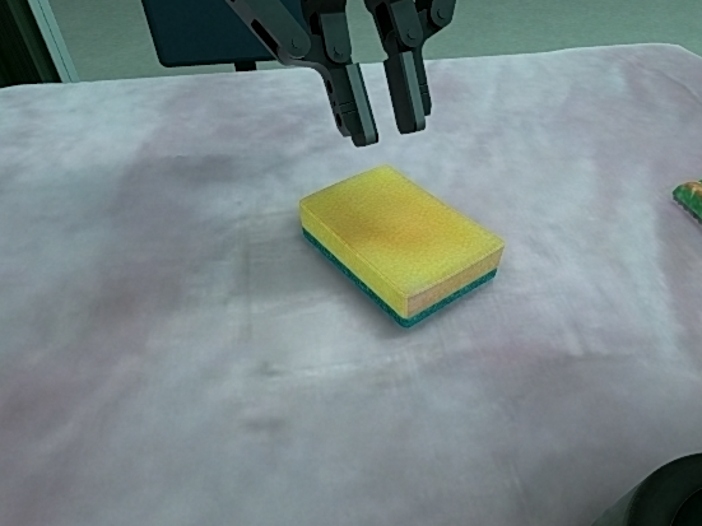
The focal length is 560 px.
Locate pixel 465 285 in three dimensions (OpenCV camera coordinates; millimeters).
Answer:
(63, 12, 299)

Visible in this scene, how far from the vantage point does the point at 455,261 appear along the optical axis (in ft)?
0.944

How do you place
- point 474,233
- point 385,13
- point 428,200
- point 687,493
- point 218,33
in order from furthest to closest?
point 218,33 → point 428,200 → point 474,233 → point 385,13 → point 687,493

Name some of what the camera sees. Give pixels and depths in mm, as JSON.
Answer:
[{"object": "yellow sponge", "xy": [417, 245], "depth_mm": 300}]

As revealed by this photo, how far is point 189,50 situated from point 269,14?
1.243m

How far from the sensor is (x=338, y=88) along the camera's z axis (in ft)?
0.869

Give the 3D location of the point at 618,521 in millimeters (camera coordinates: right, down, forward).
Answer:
(82, 79, 163)

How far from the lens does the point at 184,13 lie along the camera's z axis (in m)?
1.319

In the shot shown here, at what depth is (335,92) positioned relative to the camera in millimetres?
265

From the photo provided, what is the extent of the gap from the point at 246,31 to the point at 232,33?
0.109 ft

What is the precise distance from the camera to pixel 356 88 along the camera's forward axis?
26.3 centimetres

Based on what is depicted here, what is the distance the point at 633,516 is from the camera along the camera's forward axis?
15.8 cm

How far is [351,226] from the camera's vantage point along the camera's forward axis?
1.035ft

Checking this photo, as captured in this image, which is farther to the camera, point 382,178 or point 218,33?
point 218,33

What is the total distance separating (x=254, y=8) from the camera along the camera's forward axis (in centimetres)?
24.4

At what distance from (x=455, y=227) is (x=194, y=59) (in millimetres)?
1251

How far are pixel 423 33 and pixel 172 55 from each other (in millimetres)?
1252
